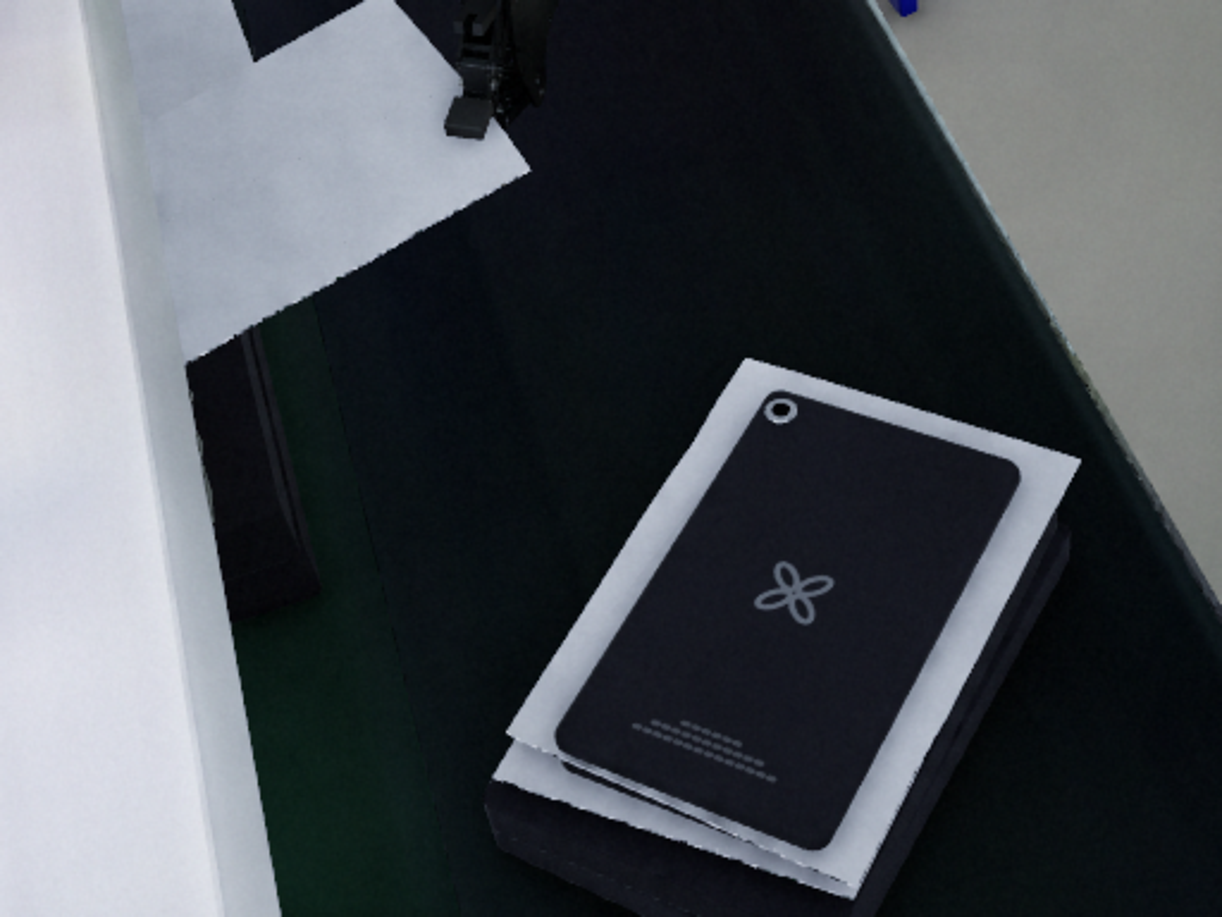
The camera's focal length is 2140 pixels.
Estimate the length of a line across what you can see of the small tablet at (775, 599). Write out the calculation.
Physical size ≈ 12.3 cm
Endpoints: (670, 544), (918, 675)
Size in pixels = sqrt((918 - 670)^2 + (675 - 544)^2) = 280 px
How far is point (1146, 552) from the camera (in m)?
0.977
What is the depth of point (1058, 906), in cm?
86.8
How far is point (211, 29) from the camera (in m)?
1.219
